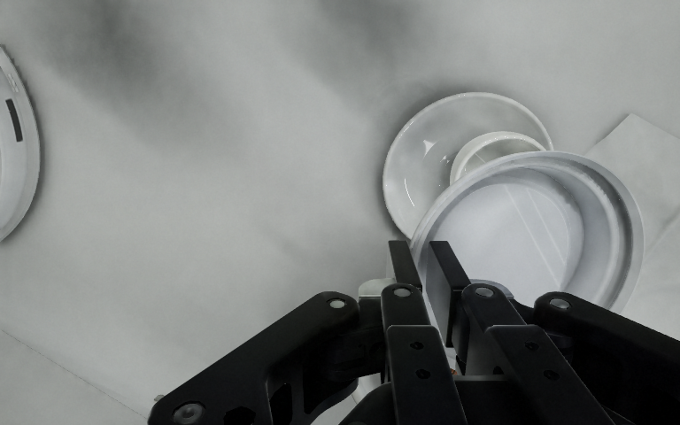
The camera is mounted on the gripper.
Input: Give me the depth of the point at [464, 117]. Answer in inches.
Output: 12.2
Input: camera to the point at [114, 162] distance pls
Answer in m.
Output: 0.338
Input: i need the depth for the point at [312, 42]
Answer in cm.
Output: 30.5
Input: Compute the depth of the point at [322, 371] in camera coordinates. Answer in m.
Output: 0.123
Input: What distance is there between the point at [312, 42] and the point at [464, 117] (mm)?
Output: 116
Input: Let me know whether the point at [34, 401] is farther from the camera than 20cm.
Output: yes
